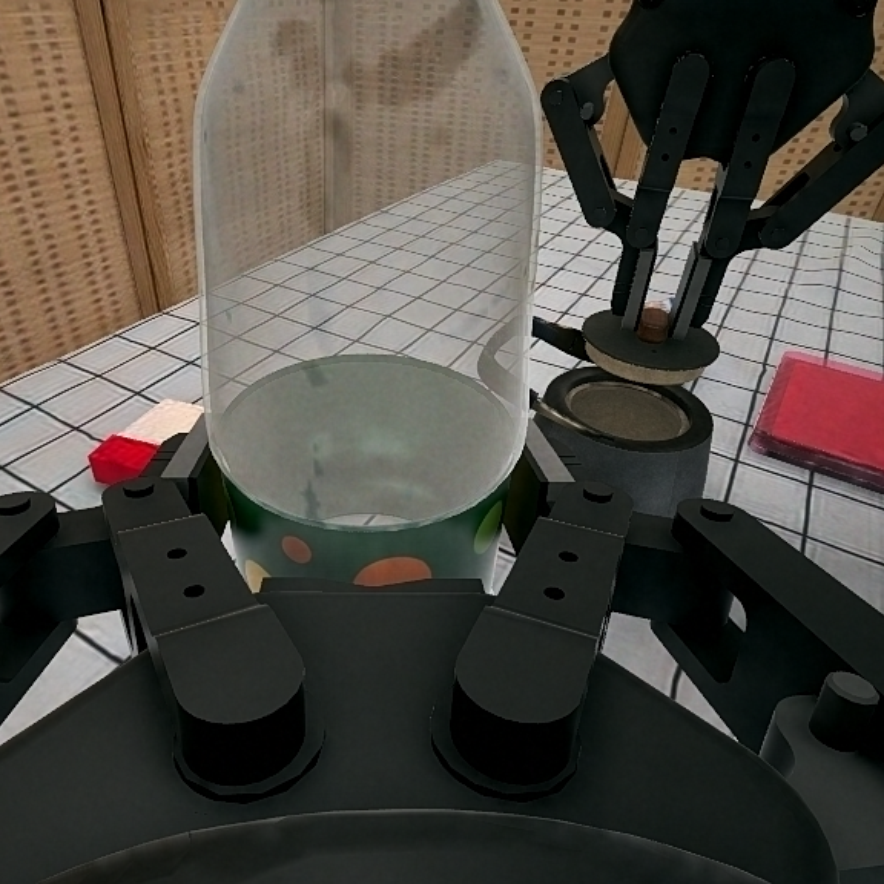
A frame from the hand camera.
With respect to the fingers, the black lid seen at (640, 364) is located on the right.
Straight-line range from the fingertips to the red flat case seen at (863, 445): thirty-five centimetres.
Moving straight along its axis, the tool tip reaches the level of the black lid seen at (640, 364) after twelve centimetres.
